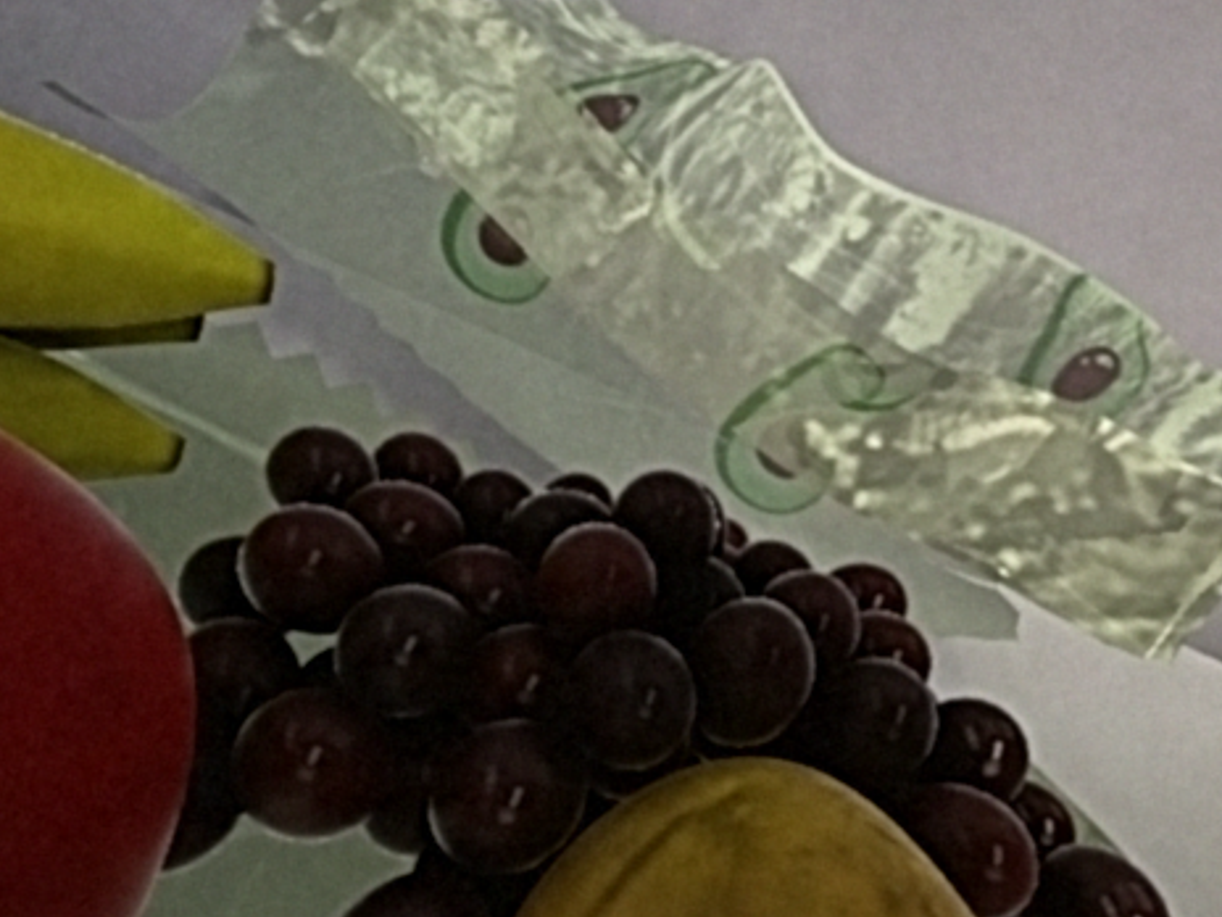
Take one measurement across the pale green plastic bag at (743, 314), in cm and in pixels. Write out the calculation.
True span ≈ 32.8 cm
Opposite edges: (253, 13), (1215, 605)
Apparent span = √((1215 - 253)² + (605 - 13)²) = 1130 px
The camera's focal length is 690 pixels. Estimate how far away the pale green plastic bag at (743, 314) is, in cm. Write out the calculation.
Distance = focal length · true span / apparent span = 690 · 32.8 / 1130 = 20.0 cm
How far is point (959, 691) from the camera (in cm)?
24.2
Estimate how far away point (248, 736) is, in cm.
8.4
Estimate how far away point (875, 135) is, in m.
0.291
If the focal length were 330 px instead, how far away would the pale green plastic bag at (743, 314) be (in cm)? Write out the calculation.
Distance = focal length · true span / apparent span = 330 · 32.8 / 1130 = 9.6 cm
